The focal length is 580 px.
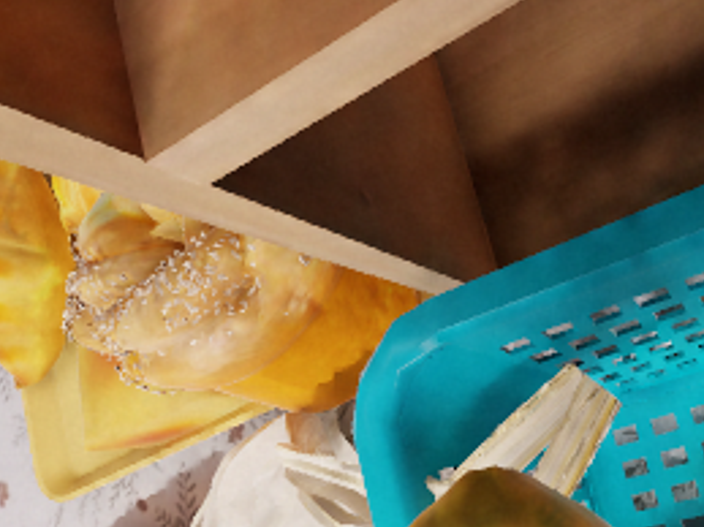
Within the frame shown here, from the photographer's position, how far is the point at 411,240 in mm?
187

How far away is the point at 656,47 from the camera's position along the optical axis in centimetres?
21.7

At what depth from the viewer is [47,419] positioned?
42.7cm

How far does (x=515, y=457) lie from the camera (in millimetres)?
142

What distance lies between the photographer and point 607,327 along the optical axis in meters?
0.149

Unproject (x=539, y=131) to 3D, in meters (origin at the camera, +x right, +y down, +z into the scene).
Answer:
(0.083, -0.054, 0.242)

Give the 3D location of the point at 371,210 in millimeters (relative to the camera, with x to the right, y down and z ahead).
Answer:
(10, -13, 174)

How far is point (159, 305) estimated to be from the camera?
211 millimetres

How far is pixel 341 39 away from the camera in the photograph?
9.6 centimetres

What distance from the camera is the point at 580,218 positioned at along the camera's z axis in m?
0.223

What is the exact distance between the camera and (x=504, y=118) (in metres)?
0.254

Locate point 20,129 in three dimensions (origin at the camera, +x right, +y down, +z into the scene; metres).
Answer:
(-0.043, -0.017, 0.108)
